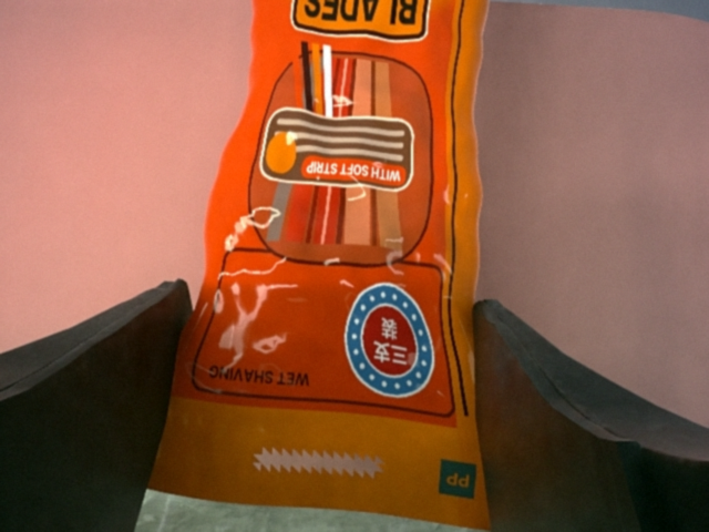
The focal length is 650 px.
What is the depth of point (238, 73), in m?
0.238
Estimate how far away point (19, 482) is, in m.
0.082
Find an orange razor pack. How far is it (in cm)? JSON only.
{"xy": [307, 290], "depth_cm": 13.8}
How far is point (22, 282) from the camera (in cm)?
21.2
